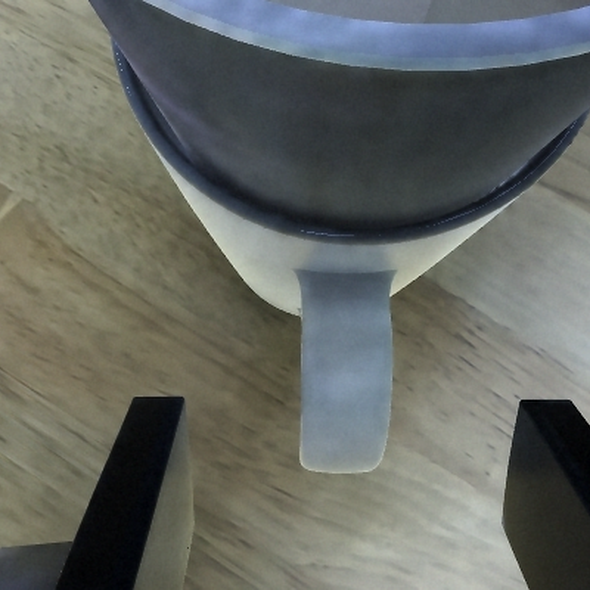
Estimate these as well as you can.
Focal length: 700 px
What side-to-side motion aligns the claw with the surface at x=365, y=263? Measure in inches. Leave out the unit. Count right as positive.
+0.2
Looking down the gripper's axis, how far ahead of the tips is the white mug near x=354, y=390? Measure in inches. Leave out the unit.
1.0
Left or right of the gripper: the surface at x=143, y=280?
left
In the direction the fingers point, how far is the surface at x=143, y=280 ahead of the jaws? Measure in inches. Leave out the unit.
5.4
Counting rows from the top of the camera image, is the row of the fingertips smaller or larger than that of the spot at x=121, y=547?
smaller
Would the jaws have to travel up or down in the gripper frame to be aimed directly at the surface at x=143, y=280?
down
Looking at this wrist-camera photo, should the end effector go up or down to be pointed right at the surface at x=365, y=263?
up
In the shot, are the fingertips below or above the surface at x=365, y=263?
below
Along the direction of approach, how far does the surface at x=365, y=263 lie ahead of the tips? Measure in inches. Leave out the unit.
1.3
